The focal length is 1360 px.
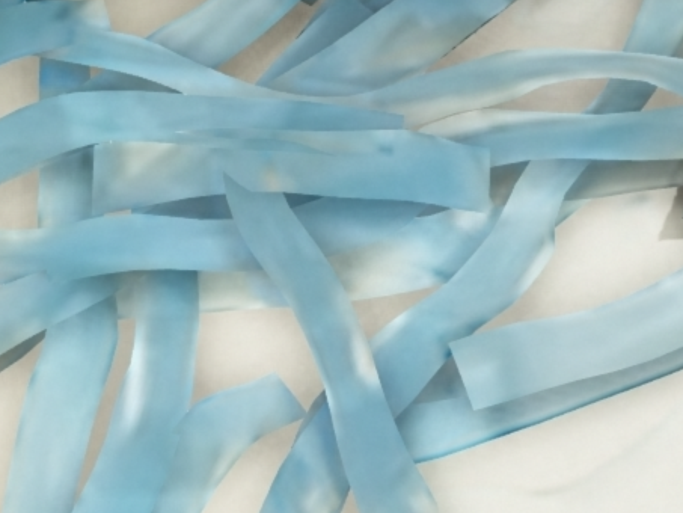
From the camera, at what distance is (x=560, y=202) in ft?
1.051

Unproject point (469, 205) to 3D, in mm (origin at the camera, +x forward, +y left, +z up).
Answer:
(306, -28, 11)

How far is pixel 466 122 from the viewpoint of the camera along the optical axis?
321mm

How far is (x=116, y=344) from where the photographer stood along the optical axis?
12.08 inches

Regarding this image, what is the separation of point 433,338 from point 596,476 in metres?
0.044

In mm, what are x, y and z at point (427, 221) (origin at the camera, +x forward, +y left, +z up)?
(318, -20, 8)

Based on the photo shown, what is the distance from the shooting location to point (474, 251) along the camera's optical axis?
0.317m

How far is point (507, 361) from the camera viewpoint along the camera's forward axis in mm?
292

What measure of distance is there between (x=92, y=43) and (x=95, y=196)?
1.65 inches

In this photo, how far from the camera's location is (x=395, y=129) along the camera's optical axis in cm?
31.7

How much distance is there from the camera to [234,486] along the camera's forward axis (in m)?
0.292

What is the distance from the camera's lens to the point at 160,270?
1.029 feet

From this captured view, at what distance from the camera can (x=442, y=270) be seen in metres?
0.315

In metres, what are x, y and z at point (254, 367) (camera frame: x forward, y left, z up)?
(0.306, 0.020, -0.025)
